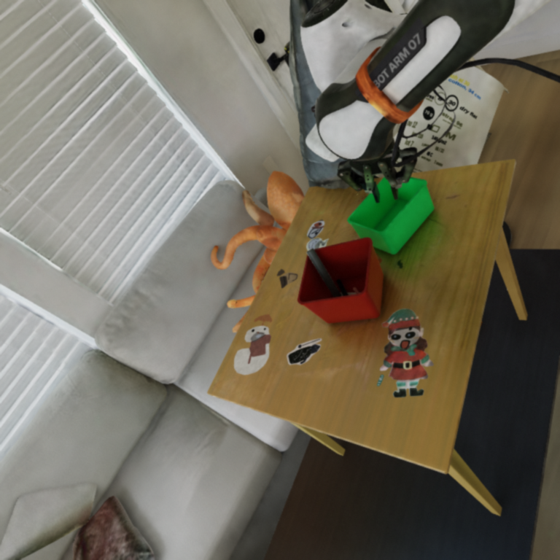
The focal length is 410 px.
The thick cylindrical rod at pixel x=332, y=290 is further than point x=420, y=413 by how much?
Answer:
0.20 m.
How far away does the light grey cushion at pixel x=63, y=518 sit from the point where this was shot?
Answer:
1.42 m.
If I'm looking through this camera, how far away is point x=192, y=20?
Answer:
1.80 m.
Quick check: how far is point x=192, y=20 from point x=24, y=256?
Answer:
1.23 m.
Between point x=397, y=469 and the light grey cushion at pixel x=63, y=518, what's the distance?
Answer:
1.16 m.
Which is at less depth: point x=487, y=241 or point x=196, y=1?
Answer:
Point x=487, y=241.
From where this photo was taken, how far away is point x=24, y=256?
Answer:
1.49 m.
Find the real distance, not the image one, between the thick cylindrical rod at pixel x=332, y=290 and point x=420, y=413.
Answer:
0.29 m.
